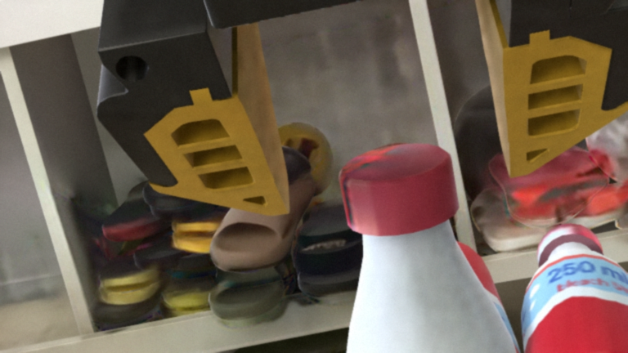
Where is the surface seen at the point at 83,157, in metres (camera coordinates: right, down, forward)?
(-0.344, -0.029, 1.764)

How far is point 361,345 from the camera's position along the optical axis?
279 mm

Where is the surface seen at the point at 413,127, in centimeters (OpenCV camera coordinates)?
(15.5, -7.7, 184.4)

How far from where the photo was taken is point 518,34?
20.9 cm

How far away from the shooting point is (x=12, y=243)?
1933mm

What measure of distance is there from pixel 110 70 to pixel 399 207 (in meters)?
0.080

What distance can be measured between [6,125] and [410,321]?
1682 mm

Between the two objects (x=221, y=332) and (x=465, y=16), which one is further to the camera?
(x=465, y=16)

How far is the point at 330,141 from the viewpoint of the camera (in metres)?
1.857

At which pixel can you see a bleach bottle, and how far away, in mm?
(400, 188), 262 mm

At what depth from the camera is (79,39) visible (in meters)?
1.821

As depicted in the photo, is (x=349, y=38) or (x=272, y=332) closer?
(x=272, y=332)

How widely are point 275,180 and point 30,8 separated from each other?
1.298m

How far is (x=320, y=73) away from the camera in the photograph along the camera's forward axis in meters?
1.823

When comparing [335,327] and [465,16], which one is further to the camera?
[465,16]

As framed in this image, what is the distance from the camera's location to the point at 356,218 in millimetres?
270

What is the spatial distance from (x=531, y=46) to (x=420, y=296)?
0.078 meters

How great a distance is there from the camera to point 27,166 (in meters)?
1.890
